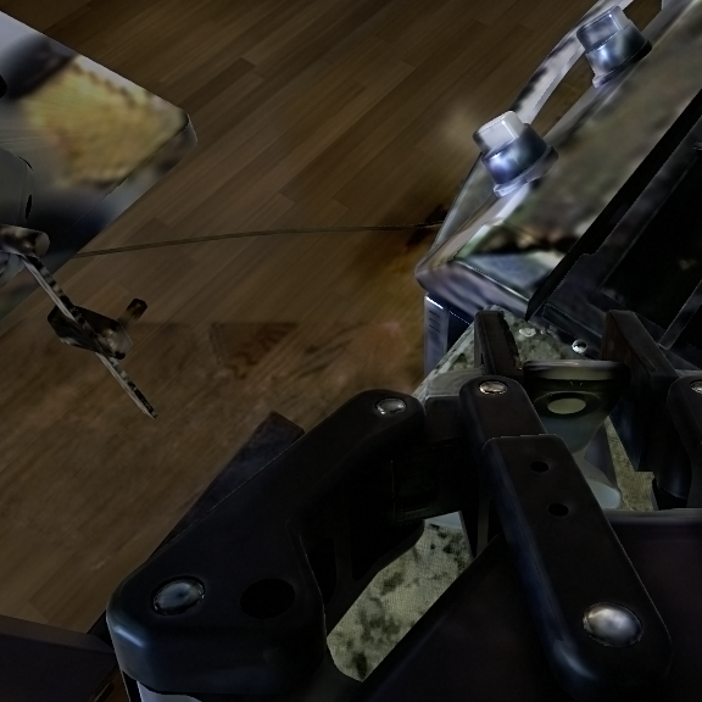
Is the gripper's aim off the stove knob at (507,152) by no more than 2 inches?
Answer: yes
Is the gripper's aim off the stove grate at (580,315) by no more than 2 inches?
Answer: no
What's the along-axis gap between the gripper tips and the stove knob at (507,152)?
Answer: 11.7 inches
Find the depth of the stove grate at (580,315).
Answer: 15.0 inches
